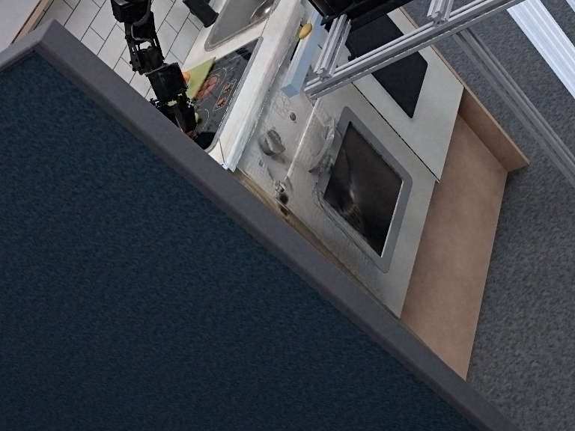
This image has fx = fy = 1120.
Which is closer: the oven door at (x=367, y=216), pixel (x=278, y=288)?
Pixel (x=278, y=288), I think.
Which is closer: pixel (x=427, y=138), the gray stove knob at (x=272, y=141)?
The gray stove knob at (x=272, y=141), I think.
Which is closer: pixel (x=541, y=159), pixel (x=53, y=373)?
Pixel (x=53, y=373), I think.
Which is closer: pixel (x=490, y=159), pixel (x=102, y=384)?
Pixel (x=102, y=384), I think.
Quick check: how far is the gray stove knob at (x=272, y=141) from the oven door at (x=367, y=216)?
I'd say 0.25 meters.
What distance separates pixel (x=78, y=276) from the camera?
1.59 meters, roughly.
